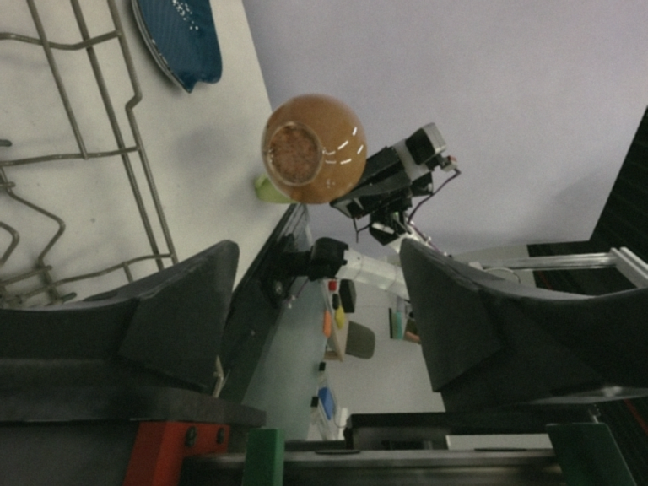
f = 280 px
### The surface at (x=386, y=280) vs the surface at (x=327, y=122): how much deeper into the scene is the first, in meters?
0.362 m

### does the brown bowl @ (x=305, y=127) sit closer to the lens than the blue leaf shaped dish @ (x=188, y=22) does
yes

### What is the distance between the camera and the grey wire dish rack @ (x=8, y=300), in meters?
0.215 m

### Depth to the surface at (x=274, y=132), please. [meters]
0.299 m

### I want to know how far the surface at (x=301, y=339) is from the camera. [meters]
0.830 m

